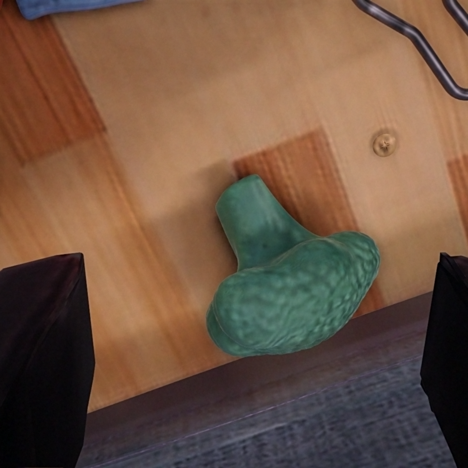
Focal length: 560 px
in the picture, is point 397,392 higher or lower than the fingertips lower
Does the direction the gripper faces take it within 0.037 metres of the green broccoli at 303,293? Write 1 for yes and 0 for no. 1
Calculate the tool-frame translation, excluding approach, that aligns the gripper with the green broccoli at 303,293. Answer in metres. right: 0.013 metres and down: 0.016 metres
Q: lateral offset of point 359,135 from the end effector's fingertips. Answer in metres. right: 0.033 metres
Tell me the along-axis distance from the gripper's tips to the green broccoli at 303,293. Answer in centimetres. approximately 4.3 centimetres
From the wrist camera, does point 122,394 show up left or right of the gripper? left
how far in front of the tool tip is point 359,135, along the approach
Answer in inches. approximately 3.4 inches
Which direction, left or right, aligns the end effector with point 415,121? right
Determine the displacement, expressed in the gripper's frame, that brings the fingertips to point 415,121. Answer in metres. right: 0.050 metres, up: 0.019 metres and forward: 0.087 metres
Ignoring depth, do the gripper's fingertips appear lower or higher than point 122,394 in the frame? higher
